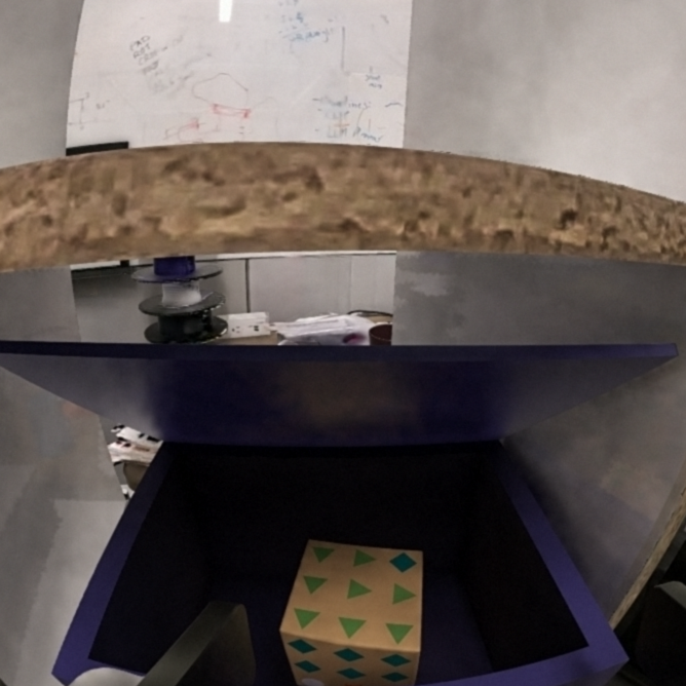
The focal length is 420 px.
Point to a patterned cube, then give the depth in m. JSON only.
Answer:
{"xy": [365, 631], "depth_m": 0.141}

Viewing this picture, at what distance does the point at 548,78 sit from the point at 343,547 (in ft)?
0.783

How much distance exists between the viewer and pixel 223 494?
20.3 cm

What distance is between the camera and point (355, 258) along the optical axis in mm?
1189

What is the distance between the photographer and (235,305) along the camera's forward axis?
3.724 ft

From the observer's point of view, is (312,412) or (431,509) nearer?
(312,412)

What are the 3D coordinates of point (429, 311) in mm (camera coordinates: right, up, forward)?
(62, 22, 290)

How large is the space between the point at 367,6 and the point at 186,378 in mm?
1268

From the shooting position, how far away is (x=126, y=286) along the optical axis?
1.022 m

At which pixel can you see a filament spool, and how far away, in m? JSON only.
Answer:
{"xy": [190, 303], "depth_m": 0.857}

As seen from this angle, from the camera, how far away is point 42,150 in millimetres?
226

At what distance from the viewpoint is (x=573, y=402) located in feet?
0.401

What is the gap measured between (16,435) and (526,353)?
279 millimetres

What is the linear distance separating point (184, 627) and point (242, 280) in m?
1.020

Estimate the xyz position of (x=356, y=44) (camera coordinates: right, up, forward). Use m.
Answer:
(0.010, 0.830, 0.953)

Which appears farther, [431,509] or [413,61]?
[413,61]

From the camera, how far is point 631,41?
0.092 m

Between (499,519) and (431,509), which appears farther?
(431,509)

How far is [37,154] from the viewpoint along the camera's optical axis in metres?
0.219
